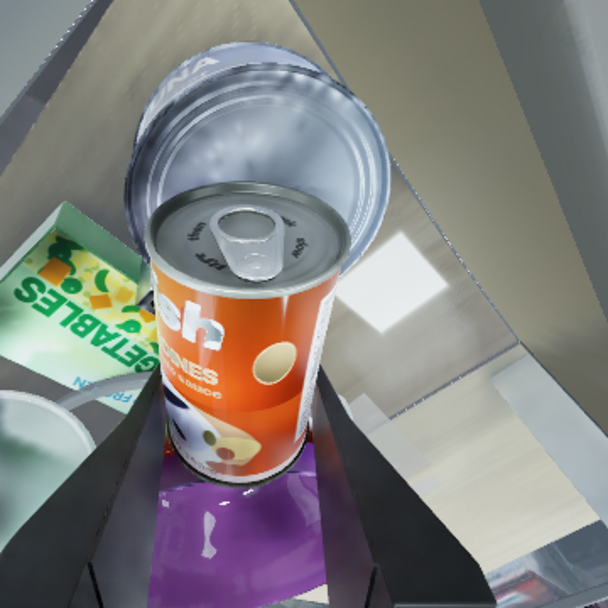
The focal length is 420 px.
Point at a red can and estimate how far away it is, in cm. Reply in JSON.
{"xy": [264, 355], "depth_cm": 10.6}
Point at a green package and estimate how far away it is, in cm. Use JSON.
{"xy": [32, 313], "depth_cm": 16.3}
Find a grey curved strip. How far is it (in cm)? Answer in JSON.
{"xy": [95, 392], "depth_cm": 18.7}
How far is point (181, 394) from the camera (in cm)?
12.4
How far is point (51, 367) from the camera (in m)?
0.181
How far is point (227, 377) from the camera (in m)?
0.110
